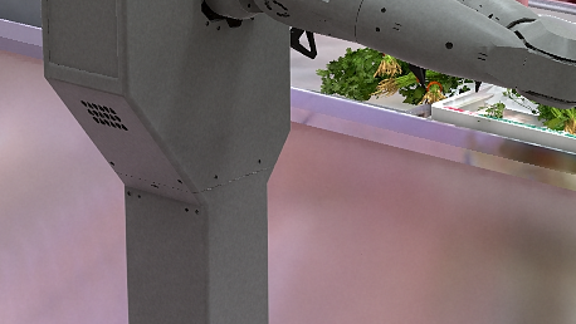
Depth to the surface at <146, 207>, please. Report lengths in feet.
Seen from the camera, the surface at <146, 207> lies at a depth of 12.4 feet.
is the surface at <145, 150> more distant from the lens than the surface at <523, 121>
no
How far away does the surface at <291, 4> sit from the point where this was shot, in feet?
From where the picture was taken, the surface at <291, 4> is about 11.5 feet away.
